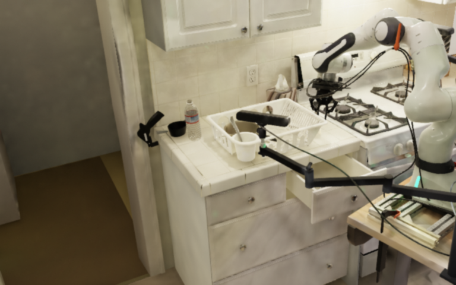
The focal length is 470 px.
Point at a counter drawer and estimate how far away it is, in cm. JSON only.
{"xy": [235, 201], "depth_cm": 196.5}
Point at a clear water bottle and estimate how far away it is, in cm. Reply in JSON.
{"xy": [190, 121], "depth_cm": 214.1}
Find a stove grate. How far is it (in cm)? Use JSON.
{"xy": [379, 110], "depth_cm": 241.6}
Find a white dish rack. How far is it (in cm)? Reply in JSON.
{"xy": [248, 142], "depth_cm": 190.7}
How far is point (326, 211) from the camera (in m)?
1.939
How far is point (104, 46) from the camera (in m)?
2.253
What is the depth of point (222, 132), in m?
2.006
